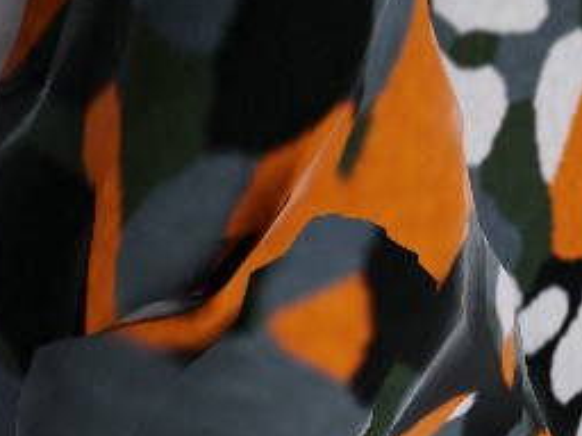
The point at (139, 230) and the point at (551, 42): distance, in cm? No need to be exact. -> About 9 centimeters
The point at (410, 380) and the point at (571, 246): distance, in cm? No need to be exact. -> About 8 centimeters
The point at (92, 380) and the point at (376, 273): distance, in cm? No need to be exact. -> About 2 centimeters
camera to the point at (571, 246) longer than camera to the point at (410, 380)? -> Yes
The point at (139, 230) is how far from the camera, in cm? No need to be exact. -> About 7 centimeters
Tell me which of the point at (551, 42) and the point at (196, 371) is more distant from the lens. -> The point at (551, 42)
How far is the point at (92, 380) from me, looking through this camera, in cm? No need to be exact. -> About 7 centimeters
